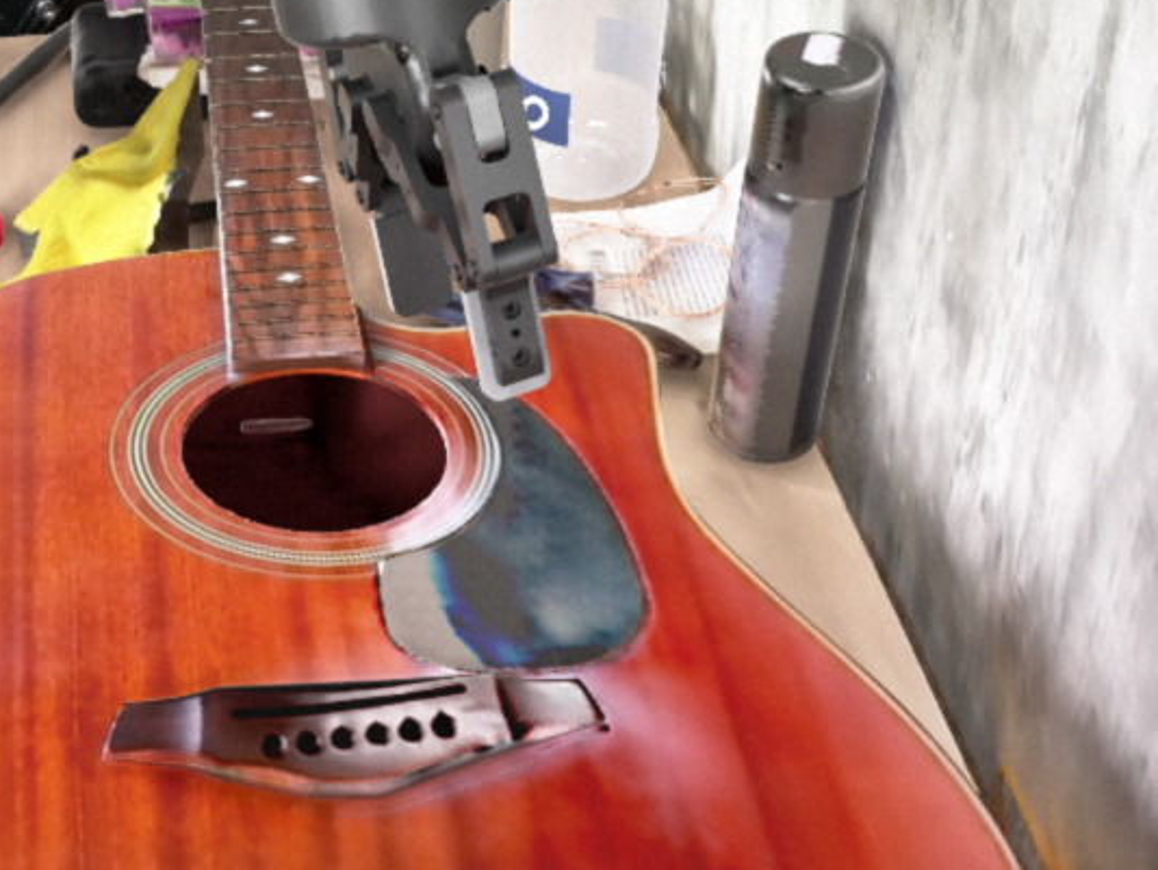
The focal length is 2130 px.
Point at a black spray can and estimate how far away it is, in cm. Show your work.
Location: (801, 261)
Endpoints: (724, 306), (838, 323)
Apparent size = sqrt((838 - 724)^2 + (323 - 306)^2) = 115 px
Real size: about 5.0 cm
Depth = focal length * real size / apparent size = 2130 * 5.0 / 115 = 92.6 cm
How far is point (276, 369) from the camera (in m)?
0.85
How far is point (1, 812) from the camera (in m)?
0.66
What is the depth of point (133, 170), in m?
1.06
